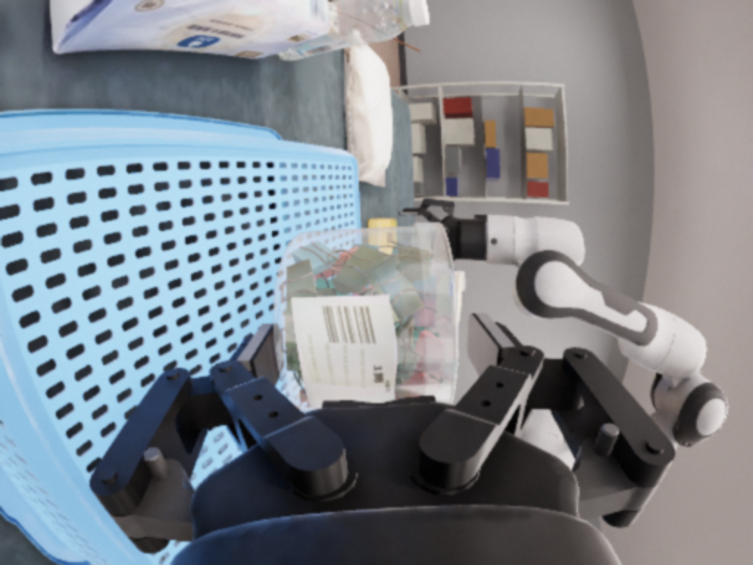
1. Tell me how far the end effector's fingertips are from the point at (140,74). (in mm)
The distance from the fingertips to the point at (140,74) is 228 mm.
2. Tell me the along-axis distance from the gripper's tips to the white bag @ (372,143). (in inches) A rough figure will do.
In the pointing direction, the distance still to close between the jaws and the white bag @ (372,143) is 15 in.
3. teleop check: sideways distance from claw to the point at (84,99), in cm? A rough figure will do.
The TCP must translate sideways to align with the point at (84,99), by 17 cm left.
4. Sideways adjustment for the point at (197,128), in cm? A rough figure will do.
I need to move sideways to line up with the point at (197,128), and the move is 13 cm left.
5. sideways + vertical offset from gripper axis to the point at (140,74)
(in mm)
Aligning the claw with the point at (140,74) in gripper coordinates takes 157 mm left and 156 mm up.
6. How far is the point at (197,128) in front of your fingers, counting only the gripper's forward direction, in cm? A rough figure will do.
The forward distance from the fingertips along the tool axis to the point at (197,128) is 10 cm.
